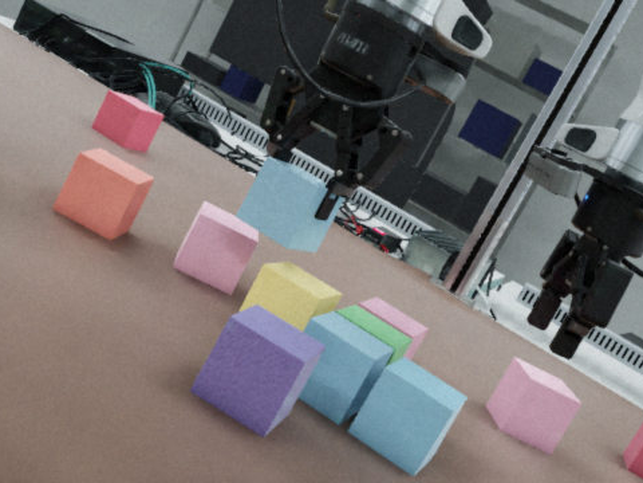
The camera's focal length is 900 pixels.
Going straight from the light blue block seen at [394, 408] to the cables seen at [113, 79] covers 123.8cm.
Going straight from the pink block seen at [520, 405] to the salmon-red block seen at [115, 188] covers 44.3cm.
Going straight from the point at [131, 385] to the purple block seen at [241, 360] covers 7.4cm.
Going straight from the point at [198, 425] to the point at [279, 376] covers 6.2cm.
Going straight from the point at [623, 408] to the point at [610, 205] covers 57.9cm.
